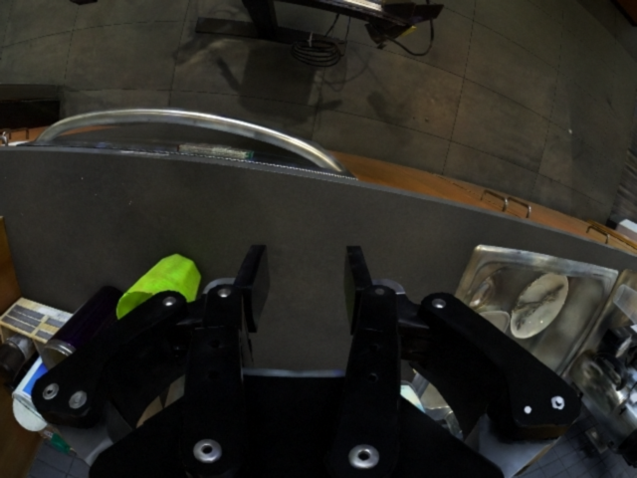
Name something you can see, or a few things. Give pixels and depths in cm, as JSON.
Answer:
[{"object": "dishwasher", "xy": [321, 159], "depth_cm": 42.5}]

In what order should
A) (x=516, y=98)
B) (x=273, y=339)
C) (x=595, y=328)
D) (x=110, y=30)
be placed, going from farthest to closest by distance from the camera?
1. (x=516, y=98)
2. (x=110, y=30)
3. (x=595, y=328)
4. (x=273, y=339)

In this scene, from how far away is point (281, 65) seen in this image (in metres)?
1.02

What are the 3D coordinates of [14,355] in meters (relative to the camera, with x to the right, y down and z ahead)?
(-0.493, 0.188, 0.282)

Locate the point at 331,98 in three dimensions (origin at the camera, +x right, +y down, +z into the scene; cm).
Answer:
(5.3, -55.2, 109.3)

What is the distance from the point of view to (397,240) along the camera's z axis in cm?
39.9

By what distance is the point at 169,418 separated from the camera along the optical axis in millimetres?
51

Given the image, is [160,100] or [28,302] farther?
[160,100]

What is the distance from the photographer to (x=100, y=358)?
0.196ft

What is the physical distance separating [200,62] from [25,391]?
3.861 ft

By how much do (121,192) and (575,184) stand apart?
2091 mm

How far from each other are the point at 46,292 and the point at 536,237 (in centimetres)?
87.3

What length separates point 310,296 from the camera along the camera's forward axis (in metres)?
0.42

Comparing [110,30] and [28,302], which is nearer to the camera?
[28,302]

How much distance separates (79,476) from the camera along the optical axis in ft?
1.12

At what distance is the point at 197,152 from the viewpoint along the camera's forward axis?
1.231ft

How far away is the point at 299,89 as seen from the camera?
42.07 inches

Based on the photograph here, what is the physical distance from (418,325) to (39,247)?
0.56 metres
